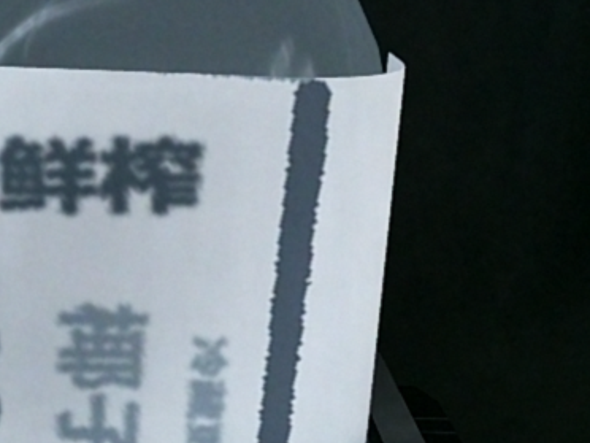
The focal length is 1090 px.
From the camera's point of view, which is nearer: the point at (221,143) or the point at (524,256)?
the point at (221,143)
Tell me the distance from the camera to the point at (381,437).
5.0 inches
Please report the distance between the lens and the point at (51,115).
4.1 inches
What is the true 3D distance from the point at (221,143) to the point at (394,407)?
1.9 inches
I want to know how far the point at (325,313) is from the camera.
4.5 inches
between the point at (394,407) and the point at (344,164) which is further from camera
the point at (394,407)
